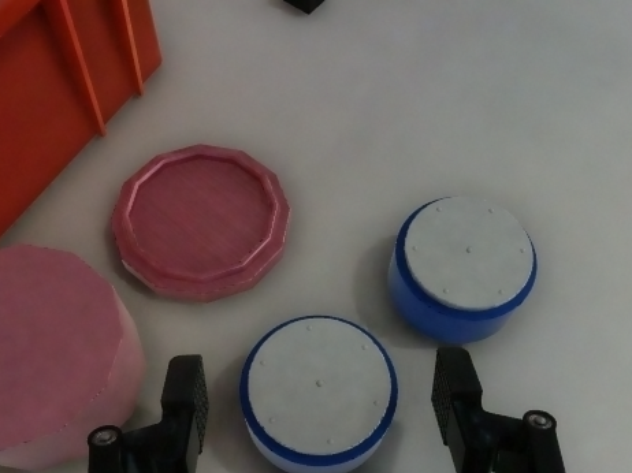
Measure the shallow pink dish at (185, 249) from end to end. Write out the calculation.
True span ≈ 5.8 cm
Edge pixels: (119, 249), (285, 196)
Span in the image = √((285 - 119)² + (249 - 196)²) = 174 px
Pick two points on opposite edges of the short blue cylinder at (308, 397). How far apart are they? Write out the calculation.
True span ≈ 4.4 cm
Edge pixels: (239, 397), (397, 397)
Span in the image = 397 - 239 = 158 px
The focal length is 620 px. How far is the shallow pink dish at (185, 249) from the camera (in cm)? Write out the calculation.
Distance = focal length × true span / span in the image = 620 × 5.8 / 174 = 20.7 cm
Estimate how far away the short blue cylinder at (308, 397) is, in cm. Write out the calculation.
Distance = focal length × true span / span in the image = 620 × 4.4 / 158 = 17.3 cm
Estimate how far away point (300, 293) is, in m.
0.21
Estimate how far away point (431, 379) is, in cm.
19.6
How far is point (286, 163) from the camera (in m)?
0.23
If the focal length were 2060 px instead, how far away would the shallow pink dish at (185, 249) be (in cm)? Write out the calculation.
Distance = focal length × true span / span in the image = 2060 × 5.8 / 174 = 68.7 cm
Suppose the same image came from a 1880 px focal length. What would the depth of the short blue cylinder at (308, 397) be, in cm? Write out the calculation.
Distance = focal length × true span / span in the image = 1880 × 4.4 / 158 = 52.4 cm
